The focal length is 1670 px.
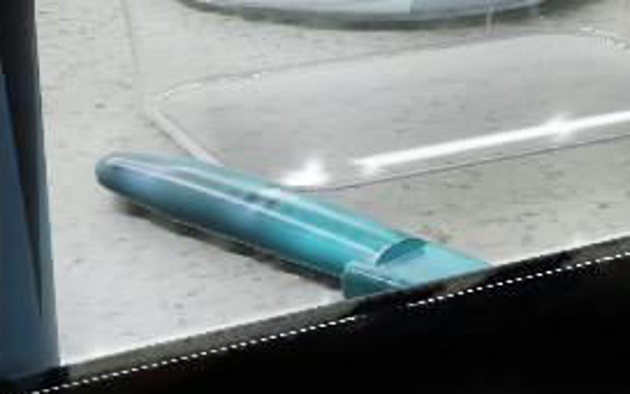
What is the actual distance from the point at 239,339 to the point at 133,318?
135 millimetres

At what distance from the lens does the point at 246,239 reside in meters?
0.393

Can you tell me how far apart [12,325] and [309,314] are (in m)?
0.046

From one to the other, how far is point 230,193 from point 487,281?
6.09 inches

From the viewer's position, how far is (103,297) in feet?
1.233

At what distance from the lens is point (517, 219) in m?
0.415

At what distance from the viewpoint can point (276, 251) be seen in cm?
38.7

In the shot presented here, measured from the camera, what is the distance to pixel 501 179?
1.446 feet

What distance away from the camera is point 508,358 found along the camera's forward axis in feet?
0.765

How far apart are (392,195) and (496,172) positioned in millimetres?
33

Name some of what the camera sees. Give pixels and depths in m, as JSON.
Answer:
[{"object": "teal long utensil", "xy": [156, 179], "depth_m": 0.411}]

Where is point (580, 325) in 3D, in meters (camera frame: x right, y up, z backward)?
(0.038, -0.018, -0.239)

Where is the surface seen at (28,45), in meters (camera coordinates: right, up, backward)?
(-0.043, 0.023, -0.250)

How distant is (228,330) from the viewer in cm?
23.7

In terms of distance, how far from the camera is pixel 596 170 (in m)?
0.446
